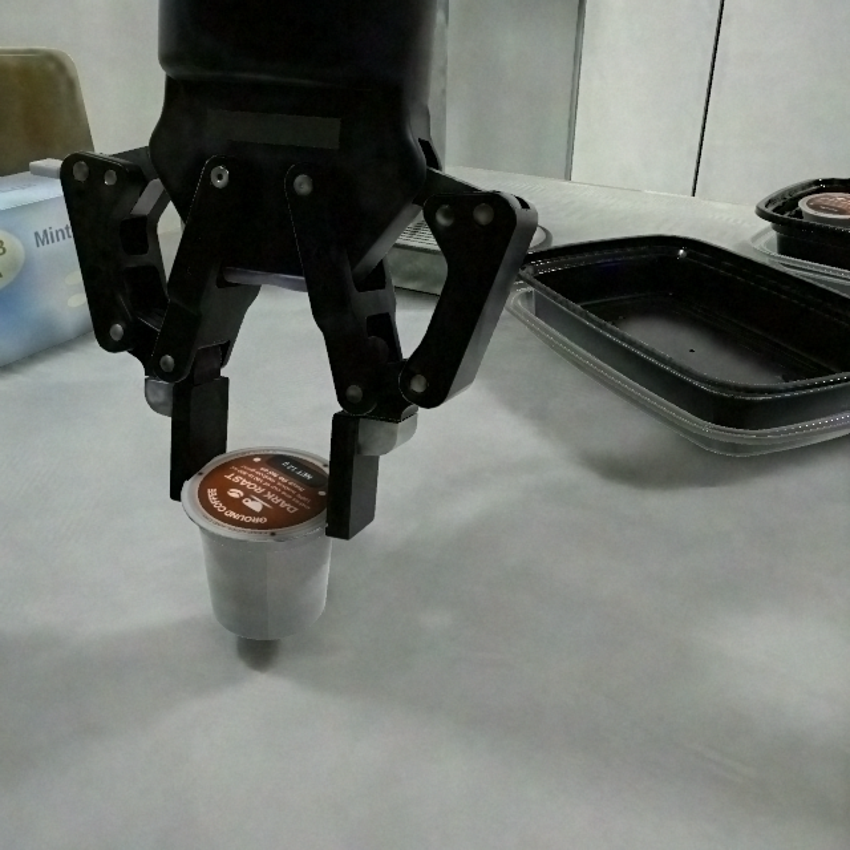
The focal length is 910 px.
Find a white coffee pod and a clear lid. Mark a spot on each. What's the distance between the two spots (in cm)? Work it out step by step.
White coffee pod: pixel (245, 496), depth ≈ 27.1 cm
Clear lid: pixel (729, 440), depth ≈ 39.5 cm
Difference across the image ≈ 18.7 cm
Depth difference = 39.5 − 27.1 = 12.4 cm
Total distance = √(difference across the image² + depth difference²) = √(18.7² + 12.4²) = 22.4 cm
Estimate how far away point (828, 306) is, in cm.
49.2
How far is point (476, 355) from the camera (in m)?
0.25
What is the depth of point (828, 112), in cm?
191.3
